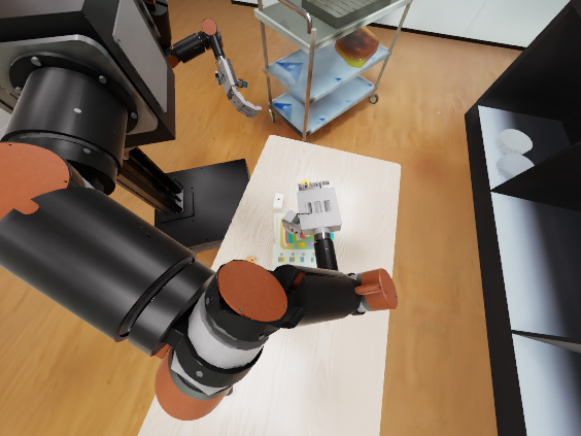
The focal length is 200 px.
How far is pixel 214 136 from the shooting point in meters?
1.86

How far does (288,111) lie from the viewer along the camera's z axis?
171.0 cm

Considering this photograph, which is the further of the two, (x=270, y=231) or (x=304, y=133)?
(x=304, y=133)

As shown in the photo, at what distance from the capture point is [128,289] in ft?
0.61

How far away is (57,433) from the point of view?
112.2 cm

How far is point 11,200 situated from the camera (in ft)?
0.73

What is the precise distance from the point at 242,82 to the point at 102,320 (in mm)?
1200

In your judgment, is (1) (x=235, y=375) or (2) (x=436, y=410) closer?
(1) (x=235, y=375)

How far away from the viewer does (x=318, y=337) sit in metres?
0.61

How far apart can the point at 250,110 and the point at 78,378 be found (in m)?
1.79

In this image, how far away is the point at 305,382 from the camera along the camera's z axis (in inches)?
22.44

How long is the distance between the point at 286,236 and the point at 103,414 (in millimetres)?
1467

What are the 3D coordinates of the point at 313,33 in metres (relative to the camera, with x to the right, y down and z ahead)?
(0.118, -0.914, 0.932)

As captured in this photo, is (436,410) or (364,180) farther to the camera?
(436,410)

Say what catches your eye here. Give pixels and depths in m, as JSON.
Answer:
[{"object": "trolley", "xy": [342, 87], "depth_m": 1.826}]

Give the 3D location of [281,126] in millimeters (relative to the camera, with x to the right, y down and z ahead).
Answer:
(-78, -911, 1900)

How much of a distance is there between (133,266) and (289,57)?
188.5 centimetres

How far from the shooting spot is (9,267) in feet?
0.62
